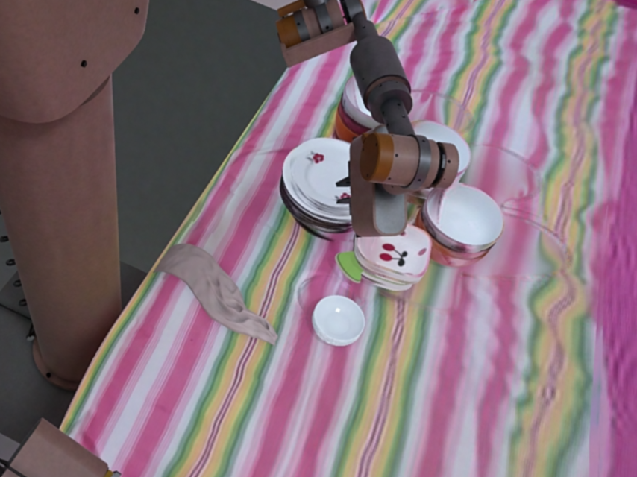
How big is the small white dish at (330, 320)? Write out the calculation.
True size ≈ 7.6 cm
Opposite edges: (314, 318), (364, 318)
Size in the image = 364 - 314 = 50 px
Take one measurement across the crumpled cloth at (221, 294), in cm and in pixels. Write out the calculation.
True size ≈ 22.9 cm
Opposite edges: (167, 251), (277, 338)
Size in the image = √((277 - 167)² + (338 - 251)²) = 140 px
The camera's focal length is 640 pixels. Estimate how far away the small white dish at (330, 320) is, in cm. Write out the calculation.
Depth = focal length · true size / size in the image = 640 · 7.6 / 50 = 97.3 cm
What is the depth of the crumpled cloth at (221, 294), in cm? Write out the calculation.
Depth = focal length · true size / size in the image = 640 · 22.9 / 140 = 104.7 cm
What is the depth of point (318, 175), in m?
1.087
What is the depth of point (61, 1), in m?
0.584
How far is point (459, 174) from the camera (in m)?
1.076
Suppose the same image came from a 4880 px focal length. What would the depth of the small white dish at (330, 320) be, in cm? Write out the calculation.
Depth = focal length · true size / size in the image = 4880 · 7.6 / 50 = 741.8 cm
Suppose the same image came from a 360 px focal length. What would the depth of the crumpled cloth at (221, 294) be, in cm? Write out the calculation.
Depth = focal length · true size / size in the image = 360 · 22.9 / 140 = 58.9 cm
